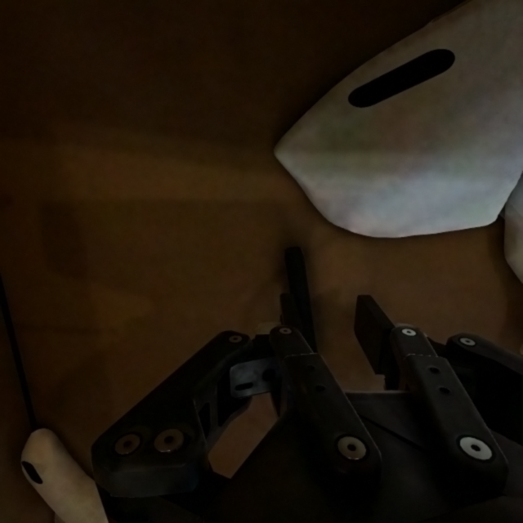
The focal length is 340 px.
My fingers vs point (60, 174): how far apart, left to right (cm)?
13.8 cm left

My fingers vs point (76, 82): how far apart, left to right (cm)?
12.0 cm left

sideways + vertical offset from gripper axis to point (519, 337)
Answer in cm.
11.7 cm right, 2.4 cm down

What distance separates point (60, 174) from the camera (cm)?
17.8 cm

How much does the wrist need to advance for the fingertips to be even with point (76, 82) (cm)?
2.1 cm

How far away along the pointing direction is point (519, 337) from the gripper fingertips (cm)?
1.7 cm

